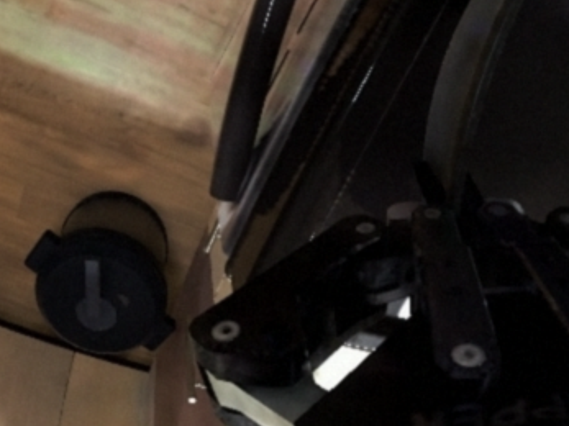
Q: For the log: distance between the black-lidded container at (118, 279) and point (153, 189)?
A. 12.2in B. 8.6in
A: A
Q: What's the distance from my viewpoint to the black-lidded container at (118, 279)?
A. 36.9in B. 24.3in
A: A
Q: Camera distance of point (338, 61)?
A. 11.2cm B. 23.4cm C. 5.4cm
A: B
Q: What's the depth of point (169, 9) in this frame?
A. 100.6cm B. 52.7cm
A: A
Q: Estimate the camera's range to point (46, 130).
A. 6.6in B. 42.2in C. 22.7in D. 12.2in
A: B
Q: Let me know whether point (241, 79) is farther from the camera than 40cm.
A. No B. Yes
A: A
